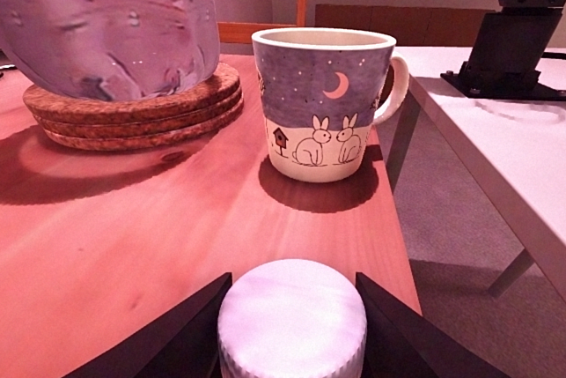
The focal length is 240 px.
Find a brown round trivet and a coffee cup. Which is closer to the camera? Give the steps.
Brown round trivet: pixel (182, 137), depth ≈ 19.8 cm
Coffee cup: pixel (334, 114), depth ≈ 12.7 cm
Depths: 12.7 < 19.8
Answer: coffee cup
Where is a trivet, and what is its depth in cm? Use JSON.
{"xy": [145, 125], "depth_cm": 18.0}
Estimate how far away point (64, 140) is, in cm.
18.4
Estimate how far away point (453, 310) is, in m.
0.815
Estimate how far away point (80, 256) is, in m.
0.112
